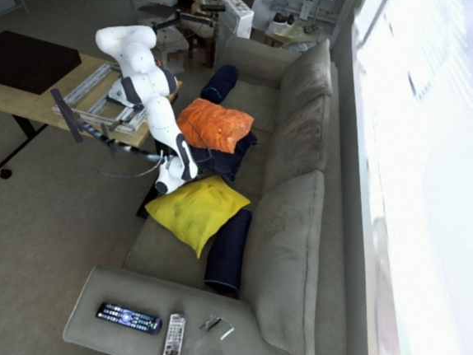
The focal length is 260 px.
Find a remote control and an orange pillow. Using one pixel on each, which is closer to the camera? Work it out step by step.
Remote control: pixel (170, 353), depth ≈ 79.7 cm
Orange pillow: pixel (208, 116), depth ≈ 142.3 cm
Compare the depths: 79.7 < 142.3
Closer to the camera: remote control
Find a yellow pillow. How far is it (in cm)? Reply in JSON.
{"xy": [199, 198], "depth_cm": 129.9}
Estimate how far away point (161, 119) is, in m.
1.03
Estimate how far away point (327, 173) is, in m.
1.36
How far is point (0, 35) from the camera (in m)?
1.53
